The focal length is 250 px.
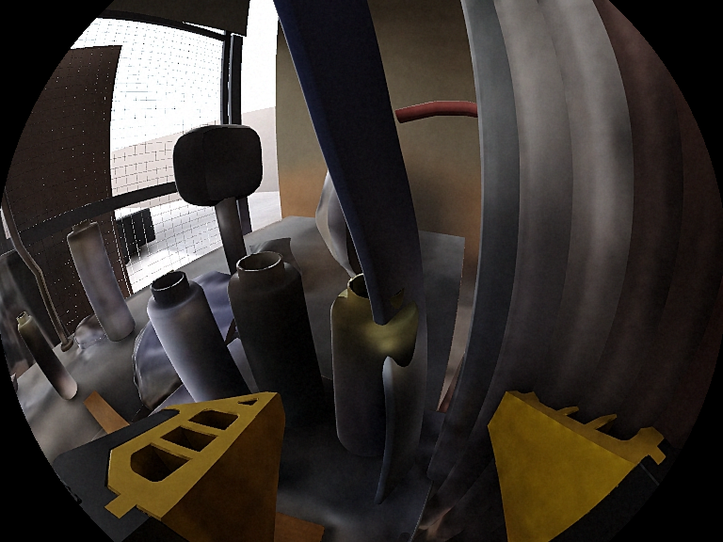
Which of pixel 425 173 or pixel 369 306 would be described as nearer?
pixel 369 306

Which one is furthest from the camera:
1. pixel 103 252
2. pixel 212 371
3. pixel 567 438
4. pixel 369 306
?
pixel 103 252

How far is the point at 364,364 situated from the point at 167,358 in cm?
21.6

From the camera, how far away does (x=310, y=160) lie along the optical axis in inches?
62.75

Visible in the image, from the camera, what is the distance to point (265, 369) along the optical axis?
0.395ft

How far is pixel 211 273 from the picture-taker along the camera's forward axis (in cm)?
33.2

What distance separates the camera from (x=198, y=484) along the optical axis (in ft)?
0.077

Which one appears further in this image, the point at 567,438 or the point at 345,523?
the point at 345,523

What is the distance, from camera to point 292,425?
5.68 inches

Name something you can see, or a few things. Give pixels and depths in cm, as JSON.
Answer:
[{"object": "black rounded block", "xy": [218, 164], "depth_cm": 22.3}, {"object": "open necked cylinder", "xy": [173, 310], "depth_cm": 9.2}, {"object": "dark cylindrical container", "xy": [284, 365], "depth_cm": 12.1}, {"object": "tall grey spool", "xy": [93, 272], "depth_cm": 19.2}]

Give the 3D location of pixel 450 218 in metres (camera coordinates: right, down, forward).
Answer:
(0.523, -0.307, 1.402)

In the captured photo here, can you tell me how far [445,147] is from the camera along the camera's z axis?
4.052ft

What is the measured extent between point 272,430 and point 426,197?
58.43 inches

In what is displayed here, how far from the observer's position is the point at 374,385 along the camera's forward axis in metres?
0.096

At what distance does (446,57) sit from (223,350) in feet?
5.221

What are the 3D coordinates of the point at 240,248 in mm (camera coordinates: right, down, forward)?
(-147, -27, 282)

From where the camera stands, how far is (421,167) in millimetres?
1341

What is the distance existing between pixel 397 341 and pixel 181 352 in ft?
0.342
